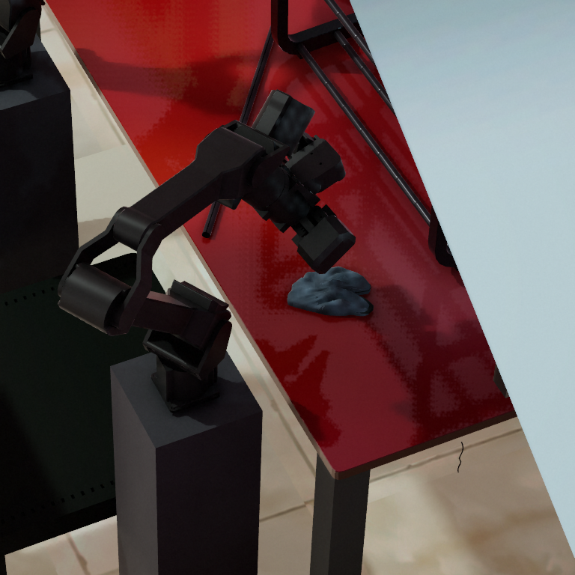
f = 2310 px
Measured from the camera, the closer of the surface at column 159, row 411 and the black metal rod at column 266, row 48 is the surface at column 159, row 411.
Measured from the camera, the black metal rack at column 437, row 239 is 9 feet away.
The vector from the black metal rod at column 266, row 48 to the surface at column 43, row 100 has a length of 1 foot.
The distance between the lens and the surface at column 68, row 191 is 11 feet.
